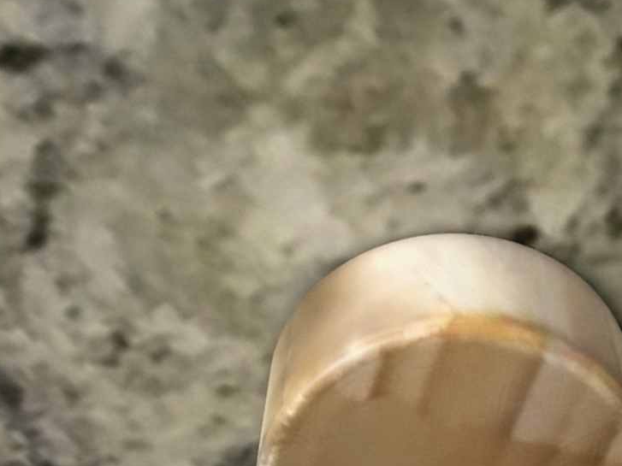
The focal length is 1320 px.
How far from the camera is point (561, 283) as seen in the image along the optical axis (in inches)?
6.46

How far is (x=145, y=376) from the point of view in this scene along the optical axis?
0.598 feet

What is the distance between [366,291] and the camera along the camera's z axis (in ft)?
0.529

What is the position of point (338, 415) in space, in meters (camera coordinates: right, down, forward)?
(0.003, 0.022, 0.155)

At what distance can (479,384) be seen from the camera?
5.99 inches

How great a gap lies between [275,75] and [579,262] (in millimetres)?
46

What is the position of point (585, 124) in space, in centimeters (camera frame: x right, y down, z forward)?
(3.4, -1.3, 16.1)

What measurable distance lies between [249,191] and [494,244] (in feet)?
0.105

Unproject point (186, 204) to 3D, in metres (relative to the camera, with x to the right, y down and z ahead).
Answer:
(-0.016, -0.004, 0.169)

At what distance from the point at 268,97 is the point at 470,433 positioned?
47mm

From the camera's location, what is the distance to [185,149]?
0.166m

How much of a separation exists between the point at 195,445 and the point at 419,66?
6.5 centimetres

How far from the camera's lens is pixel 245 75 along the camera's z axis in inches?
6.33

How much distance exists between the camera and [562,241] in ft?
0.554

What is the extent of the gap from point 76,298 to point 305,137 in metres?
0.039

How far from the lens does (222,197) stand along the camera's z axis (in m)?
0.169

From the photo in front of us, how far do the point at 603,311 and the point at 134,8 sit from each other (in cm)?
7.0

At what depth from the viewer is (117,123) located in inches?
6.48
